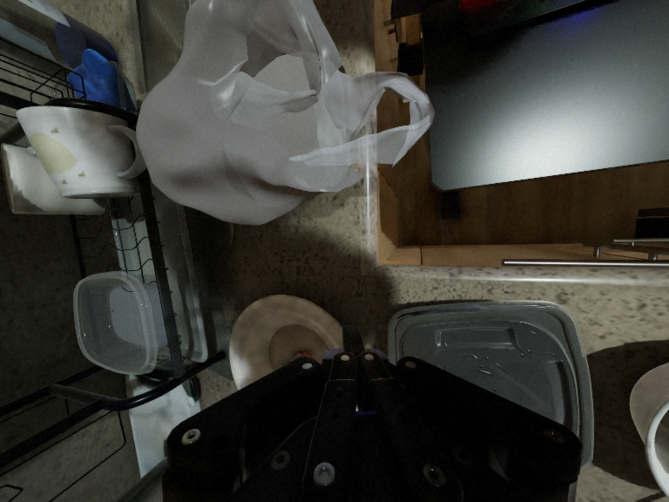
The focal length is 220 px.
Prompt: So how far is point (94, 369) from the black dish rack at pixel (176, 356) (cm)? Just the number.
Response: 23.4

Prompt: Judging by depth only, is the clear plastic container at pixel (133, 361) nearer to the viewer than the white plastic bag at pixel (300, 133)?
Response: no

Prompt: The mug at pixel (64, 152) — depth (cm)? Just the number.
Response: 27.1

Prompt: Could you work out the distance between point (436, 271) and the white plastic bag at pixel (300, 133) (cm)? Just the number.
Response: 26.5

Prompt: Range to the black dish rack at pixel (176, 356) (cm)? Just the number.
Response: 34.2

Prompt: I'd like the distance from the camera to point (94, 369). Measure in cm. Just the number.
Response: 42.0

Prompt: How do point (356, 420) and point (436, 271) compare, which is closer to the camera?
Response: point (356, 420)

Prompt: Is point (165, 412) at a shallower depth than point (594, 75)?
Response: no

